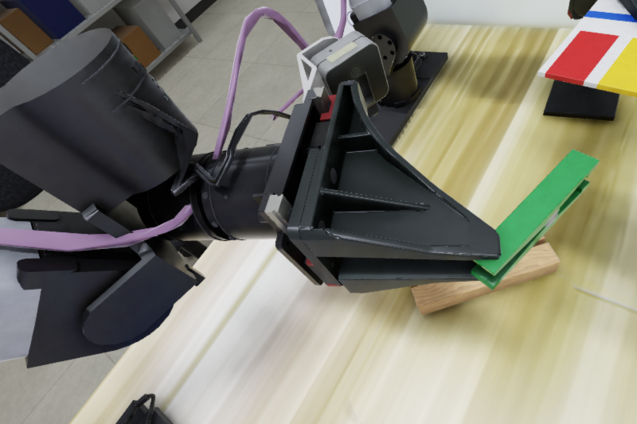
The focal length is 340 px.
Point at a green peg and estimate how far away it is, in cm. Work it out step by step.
Location: (522, 231)
Edges: (477, 278), (589, 156)
Span in pixels = sqrt((589 - 477)**2 + (278 - 156)**2) = 166 px
Physical span ~ 7.3 cm
Distance = focal length * physical span / span in pixels = 340 * 7.3 / 166 = 15.0 cm
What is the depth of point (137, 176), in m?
0.171
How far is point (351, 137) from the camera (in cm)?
17.5
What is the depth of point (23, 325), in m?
0.161
